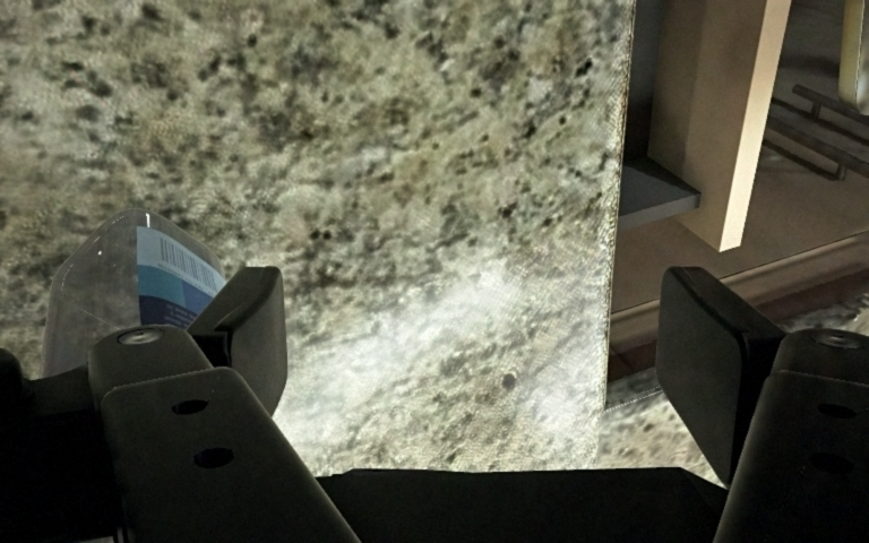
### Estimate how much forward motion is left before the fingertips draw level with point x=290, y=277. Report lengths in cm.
About 19.5 cm

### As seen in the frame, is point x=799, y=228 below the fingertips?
Nope

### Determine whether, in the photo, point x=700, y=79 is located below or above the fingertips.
Above

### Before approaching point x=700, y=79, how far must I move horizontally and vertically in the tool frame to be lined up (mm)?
171 mm right, 38 mm up

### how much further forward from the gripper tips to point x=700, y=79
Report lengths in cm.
About 35.8 cm

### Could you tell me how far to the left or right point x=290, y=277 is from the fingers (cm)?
7.5 cm left

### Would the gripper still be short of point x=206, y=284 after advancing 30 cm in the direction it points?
Nope

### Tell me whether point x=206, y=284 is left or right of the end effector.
Left

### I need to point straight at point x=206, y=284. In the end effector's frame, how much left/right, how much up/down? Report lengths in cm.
9.5 cm left, 3.6 cm down

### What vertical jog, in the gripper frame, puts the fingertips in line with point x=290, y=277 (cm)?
5.1 cm down

